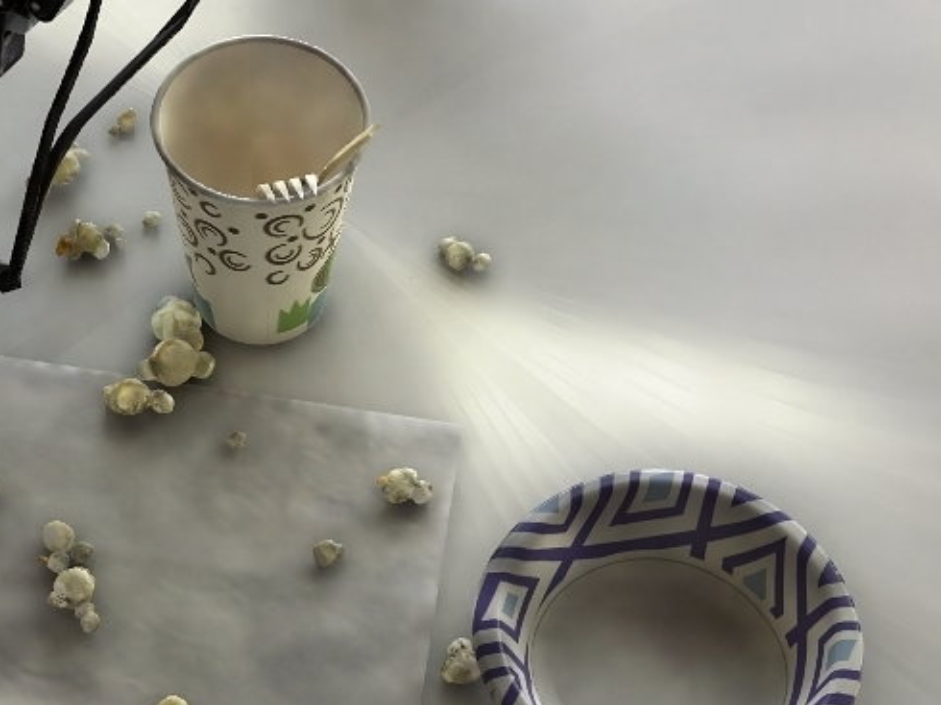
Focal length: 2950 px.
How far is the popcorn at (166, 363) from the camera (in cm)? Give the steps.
True size ≈ 3.1 cm
Opposite edges: (140, 363), (214, 363)
Size in pixels = 214 − 140 = 74 px
Depth = focal length × true size / size in pixels = 2950 × 3.1 / 74 = 123.6 cm
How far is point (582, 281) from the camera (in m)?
1.282
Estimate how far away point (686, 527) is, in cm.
118.9
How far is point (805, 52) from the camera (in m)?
1.350
